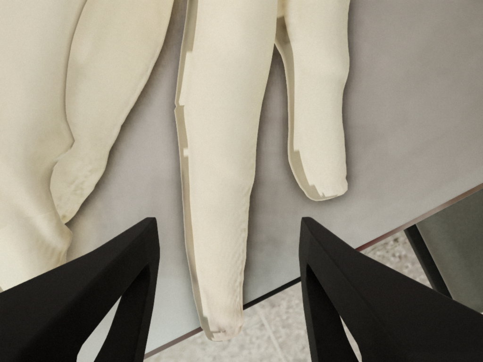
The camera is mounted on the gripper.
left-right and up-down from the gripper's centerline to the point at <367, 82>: Right: 0.06 m and up: 0.02 m.
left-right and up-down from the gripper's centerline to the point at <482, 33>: Right: 0.11 m and up: 0.04 m.
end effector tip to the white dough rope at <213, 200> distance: 0.04 m.
